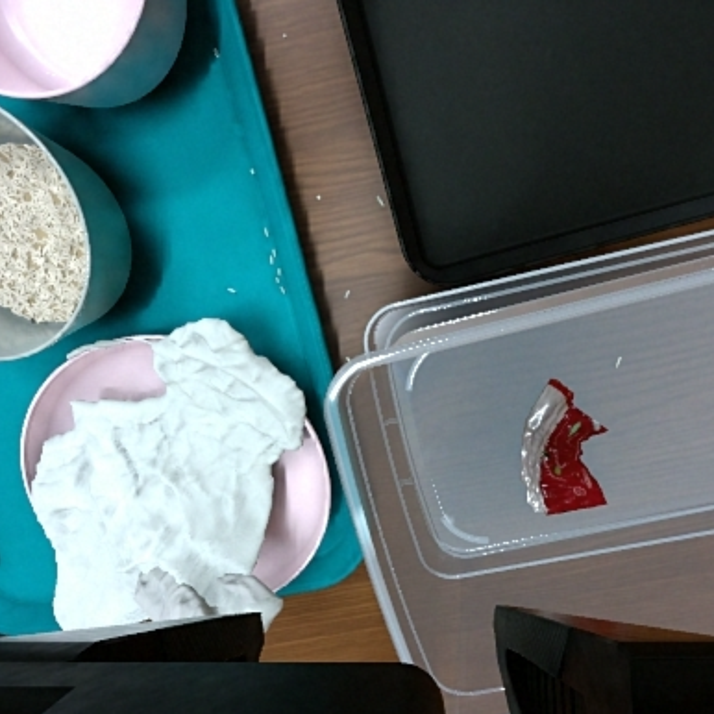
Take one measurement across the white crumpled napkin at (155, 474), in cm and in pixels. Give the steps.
Actual size ≈ 13.8 cm
Opposite edges: (37, 473), (271, 475)
Size in pixels = √((271 − 37)² + (475 − 473)²) = 234 px
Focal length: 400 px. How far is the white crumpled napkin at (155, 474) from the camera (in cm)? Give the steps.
Distance = focal length × actual size / size in pixels = 400 × 13.8 / 234 = 23.6 cm
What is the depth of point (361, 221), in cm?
22.8
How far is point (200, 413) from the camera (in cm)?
22.5
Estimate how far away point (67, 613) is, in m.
0.25
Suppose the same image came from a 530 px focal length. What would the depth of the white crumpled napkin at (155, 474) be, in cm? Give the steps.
Distance = focal length × actual size / size in pixels = 530 × 13.8 / 234 = 31.3 cm
